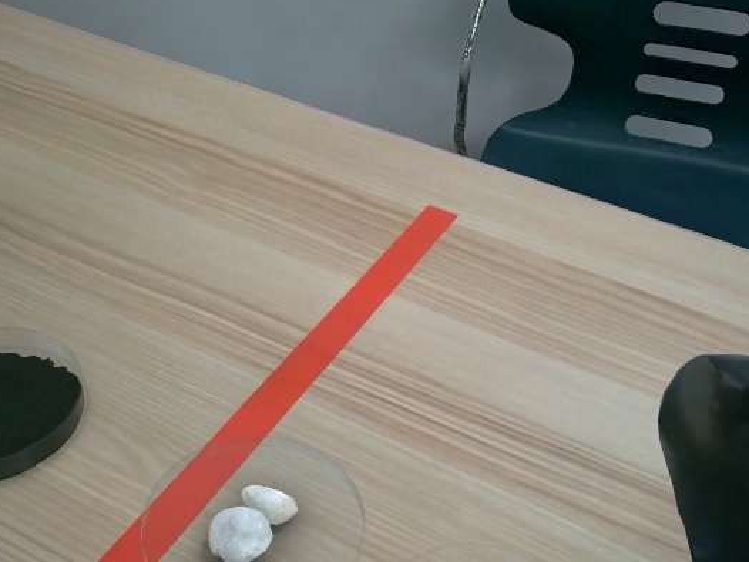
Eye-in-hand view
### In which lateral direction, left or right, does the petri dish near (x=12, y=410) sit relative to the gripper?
Left, that's it.

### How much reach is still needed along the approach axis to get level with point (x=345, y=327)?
Around 13 inches to go.

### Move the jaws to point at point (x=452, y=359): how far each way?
Move the gripper 2 inches right and 9 inches down.

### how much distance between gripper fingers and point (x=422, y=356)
Around 15 inches, I'd say.

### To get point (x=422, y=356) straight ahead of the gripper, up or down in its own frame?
For pointing at point (x=422, y=356), the required vertical shift in gripper coordinates is down.

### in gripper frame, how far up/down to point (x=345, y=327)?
The up/down offset of point (x=345, y=327) from the tool axis, in the gripper's frame, is 9 inches down.

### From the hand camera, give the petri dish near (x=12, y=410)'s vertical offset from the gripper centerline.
Looks like 9 inches down.

